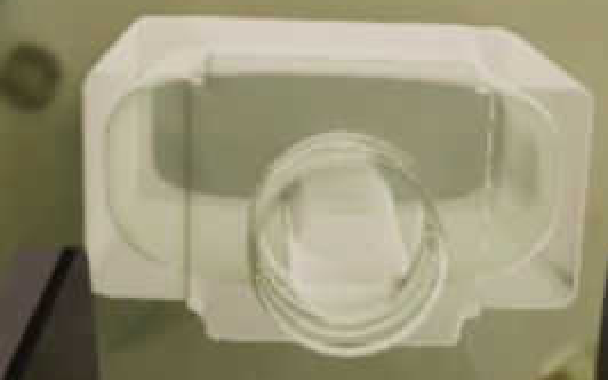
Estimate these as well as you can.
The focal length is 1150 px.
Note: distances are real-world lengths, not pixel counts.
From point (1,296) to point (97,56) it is twenty-two centimetres.
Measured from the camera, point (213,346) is thirty-four centimetres away.
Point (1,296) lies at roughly eleven centimetres from the camera.
